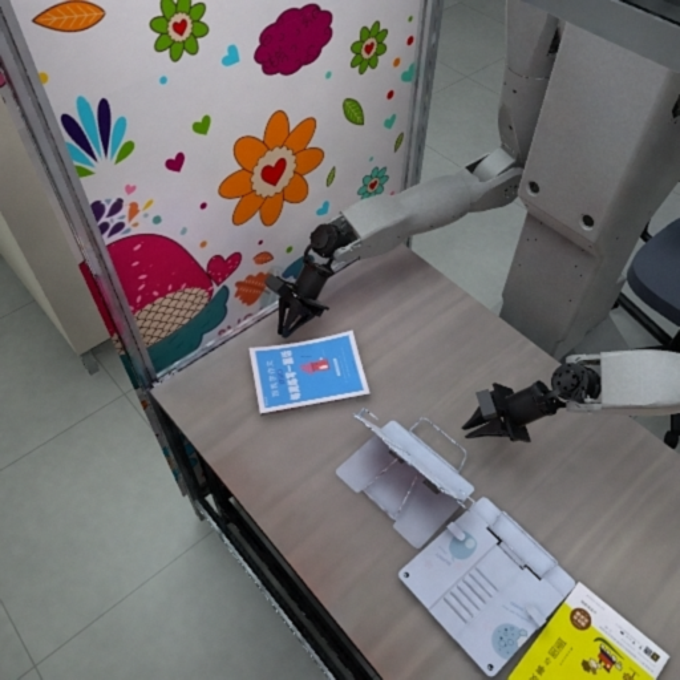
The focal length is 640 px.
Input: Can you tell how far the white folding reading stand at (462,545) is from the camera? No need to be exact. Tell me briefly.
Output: Roughly 1.1 metres.
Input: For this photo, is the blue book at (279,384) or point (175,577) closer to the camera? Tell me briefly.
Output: It looks like the blue book at (279,384) is nearer.
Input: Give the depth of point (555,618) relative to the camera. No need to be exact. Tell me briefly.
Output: It's 1.0 metres away.
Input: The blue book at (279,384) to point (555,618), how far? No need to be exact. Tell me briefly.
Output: Approximately 0.7 metres.
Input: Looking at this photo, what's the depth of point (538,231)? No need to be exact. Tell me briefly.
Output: 1.3 metres.
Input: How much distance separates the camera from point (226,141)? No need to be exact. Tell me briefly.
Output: Its depth is about 1.1 metres.
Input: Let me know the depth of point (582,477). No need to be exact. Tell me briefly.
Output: Approximately 1.2 metres.
